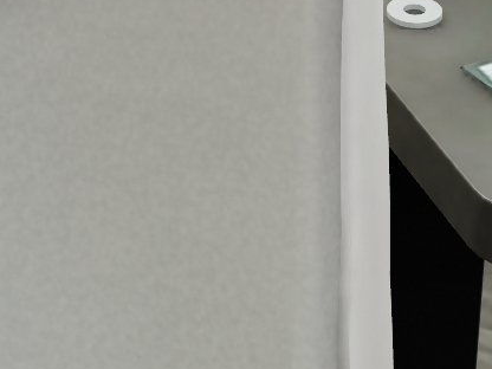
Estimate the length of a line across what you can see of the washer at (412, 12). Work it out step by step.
Actual span ≈ 1.9 cm
Opposite edges: (387, 12), (442, 12)
Apparent span = 442 - 387 = 55 px
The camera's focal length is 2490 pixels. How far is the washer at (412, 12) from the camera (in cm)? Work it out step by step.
Distance = focal length × actual span / apparent span = 2490 × 1.9 / 55 = 86.0 cm
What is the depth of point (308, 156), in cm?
51.1
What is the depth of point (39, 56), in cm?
53.4
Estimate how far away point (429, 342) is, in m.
1.14
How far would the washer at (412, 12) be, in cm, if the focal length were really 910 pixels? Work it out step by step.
Distance = focal length × actual span / apparent span = 910 × 1.9 / 55 = 31.4 cm
